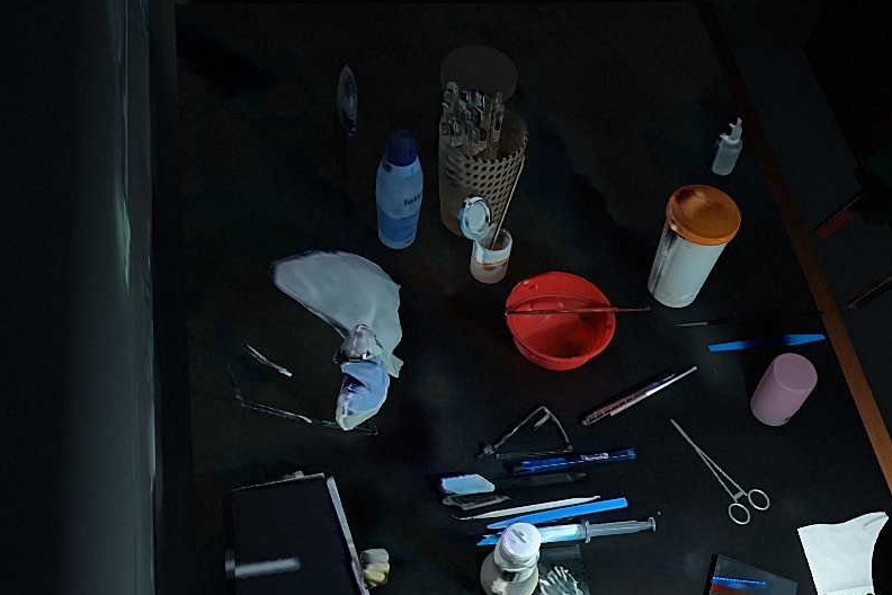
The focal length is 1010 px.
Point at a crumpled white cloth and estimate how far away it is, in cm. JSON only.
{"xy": [371, 302], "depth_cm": 100.6}
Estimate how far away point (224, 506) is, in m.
0.900
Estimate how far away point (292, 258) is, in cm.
101.8
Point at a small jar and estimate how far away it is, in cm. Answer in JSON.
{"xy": [482, 271], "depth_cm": 108.3}
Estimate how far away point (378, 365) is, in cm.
94.8
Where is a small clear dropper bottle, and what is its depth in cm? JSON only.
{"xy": [724, 145], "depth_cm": 119.9}
